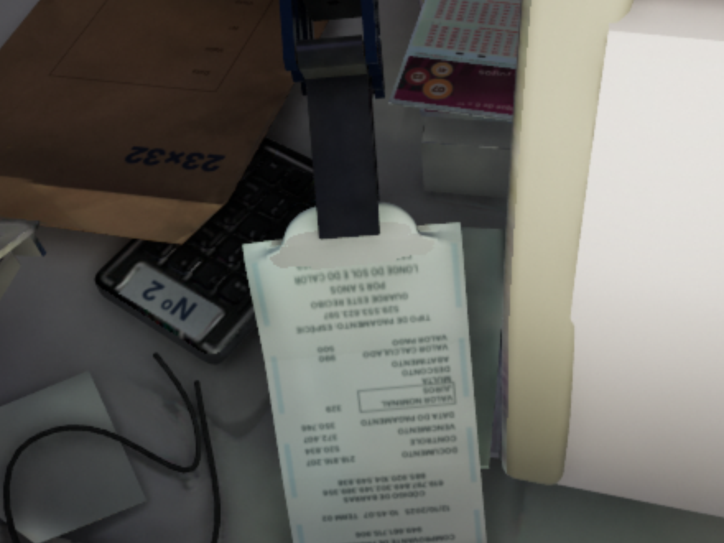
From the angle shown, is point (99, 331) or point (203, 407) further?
point (99, 331)

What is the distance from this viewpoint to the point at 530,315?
0.28 m

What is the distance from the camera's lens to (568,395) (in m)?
0.32

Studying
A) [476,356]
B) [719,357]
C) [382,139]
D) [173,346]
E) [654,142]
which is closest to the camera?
[654,142]

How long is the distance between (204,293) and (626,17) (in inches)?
13.36

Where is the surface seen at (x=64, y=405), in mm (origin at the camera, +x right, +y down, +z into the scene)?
(-154, 69, 482)

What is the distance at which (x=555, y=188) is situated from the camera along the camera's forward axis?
0.24 metres

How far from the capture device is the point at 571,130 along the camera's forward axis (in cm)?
22.9

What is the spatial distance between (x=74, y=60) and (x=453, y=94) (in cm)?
29.6

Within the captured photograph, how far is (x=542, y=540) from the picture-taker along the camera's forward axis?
42.1 centimetres

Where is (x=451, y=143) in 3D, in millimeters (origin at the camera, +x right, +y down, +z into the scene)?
(51, -72, 510)

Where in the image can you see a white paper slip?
(343, 435)

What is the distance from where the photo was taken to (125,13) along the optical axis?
2.196ft

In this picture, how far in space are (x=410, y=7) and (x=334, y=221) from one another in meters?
0.37

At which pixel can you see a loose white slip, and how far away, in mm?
(51, 479), 454 mm

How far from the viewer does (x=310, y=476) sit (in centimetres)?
37.8

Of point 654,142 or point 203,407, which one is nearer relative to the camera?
point 654,142

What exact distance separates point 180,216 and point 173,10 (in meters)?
0.22

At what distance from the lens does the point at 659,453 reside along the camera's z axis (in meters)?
0.34
